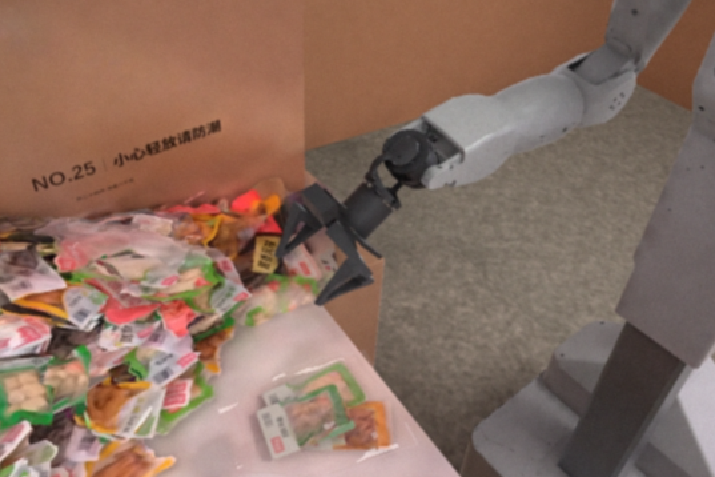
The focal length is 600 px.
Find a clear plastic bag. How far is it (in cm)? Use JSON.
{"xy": [325, 443], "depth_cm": 82.9}
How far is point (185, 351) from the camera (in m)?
0.904
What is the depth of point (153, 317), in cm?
90.6
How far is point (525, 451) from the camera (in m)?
1.436
